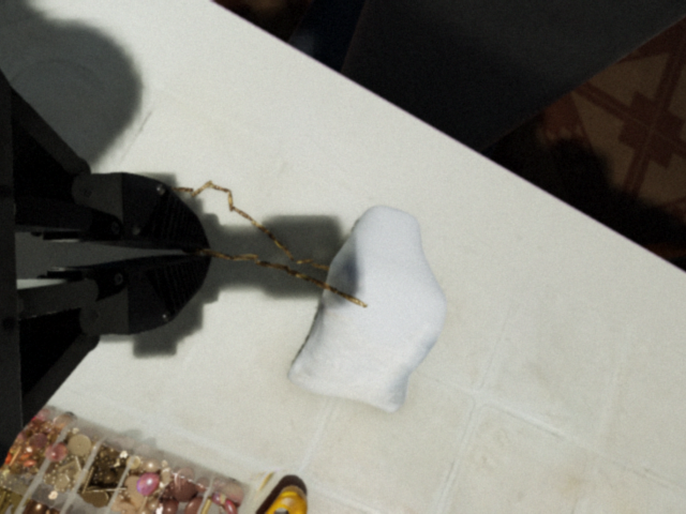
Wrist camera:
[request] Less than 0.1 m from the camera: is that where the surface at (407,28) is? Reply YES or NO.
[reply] NO
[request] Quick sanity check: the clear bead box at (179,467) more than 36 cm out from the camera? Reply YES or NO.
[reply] NO
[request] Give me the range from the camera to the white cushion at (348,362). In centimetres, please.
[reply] Roughly 19.4 cm from the viewpoint.
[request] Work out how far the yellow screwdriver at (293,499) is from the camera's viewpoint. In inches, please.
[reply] I'd estimate 8.1 in.
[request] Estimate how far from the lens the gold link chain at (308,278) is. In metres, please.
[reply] Depth: 0.178 m.
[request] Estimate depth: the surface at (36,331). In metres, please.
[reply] About 0.100 m from the camera.
